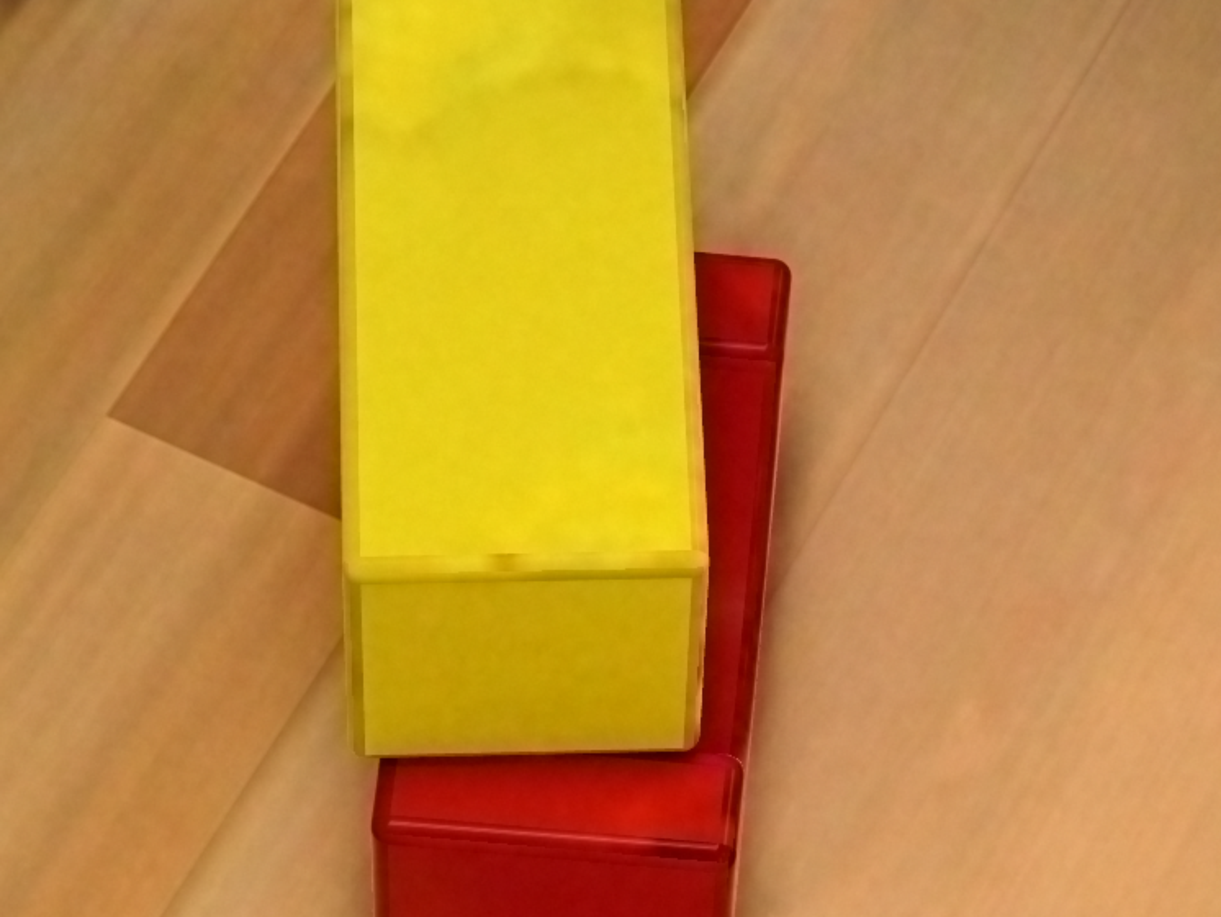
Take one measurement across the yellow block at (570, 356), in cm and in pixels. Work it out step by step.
True span ≈ 2.8 cm
Opposite edges: (339, 360), (698, 354)
Span in the image = sqrt((698 - 339)^2 + (360 - 354)^2) = 359 px
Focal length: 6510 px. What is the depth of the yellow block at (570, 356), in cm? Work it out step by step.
Depth = focal length * true span / span in the image = 6510 * 2.8 / 359 = 50.8 cm
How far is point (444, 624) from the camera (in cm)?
50.8
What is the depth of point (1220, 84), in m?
0.606
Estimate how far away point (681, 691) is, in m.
0.519
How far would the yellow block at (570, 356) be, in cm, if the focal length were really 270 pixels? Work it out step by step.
Depth = focal length * true span / span in the image = 270 * 2.8 / 359 = 2.1 cm
